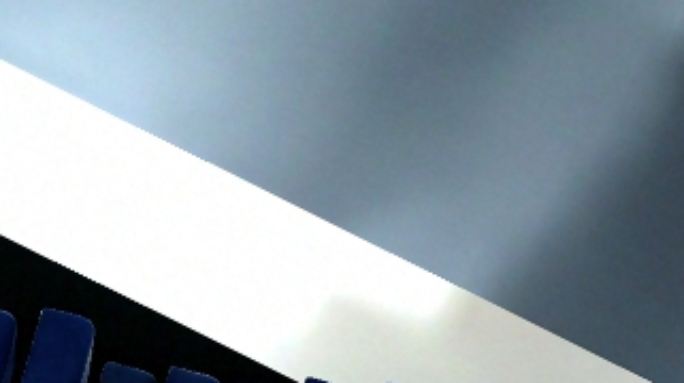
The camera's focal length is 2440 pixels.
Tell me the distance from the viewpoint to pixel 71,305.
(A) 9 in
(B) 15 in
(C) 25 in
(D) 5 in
(C) 25 in

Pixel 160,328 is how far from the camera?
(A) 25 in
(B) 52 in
(A) 25 in

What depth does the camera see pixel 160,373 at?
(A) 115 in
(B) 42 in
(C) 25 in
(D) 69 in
(C) 25 in

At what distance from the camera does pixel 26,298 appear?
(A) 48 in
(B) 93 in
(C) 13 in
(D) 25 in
(D) 25 in

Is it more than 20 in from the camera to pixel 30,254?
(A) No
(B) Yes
(B) Yes

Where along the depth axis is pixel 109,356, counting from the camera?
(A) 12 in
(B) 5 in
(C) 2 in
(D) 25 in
(D) 25 in

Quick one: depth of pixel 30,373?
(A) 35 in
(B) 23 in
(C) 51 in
(B) 23 in

